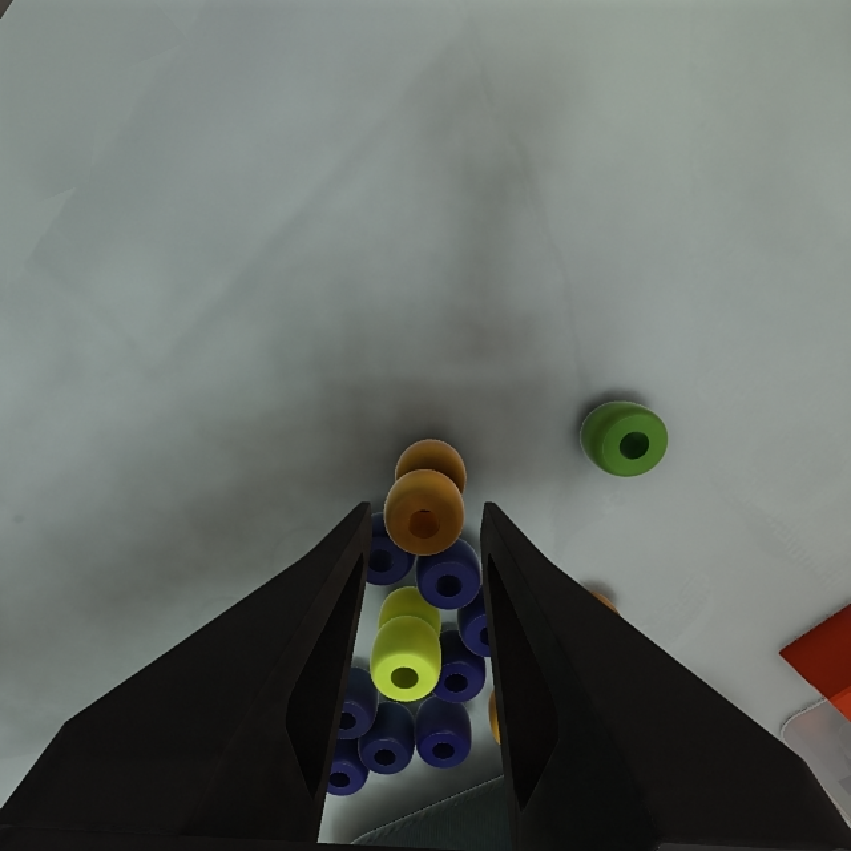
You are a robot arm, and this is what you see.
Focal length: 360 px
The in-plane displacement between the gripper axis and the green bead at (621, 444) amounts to 78mm right and 1mm up.
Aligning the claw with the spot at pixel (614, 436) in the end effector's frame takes 68mm right and 12mm up.
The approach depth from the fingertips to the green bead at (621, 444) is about 43mm.
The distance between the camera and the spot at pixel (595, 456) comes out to 136mm.
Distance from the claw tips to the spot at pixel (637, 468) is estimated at 83mm.
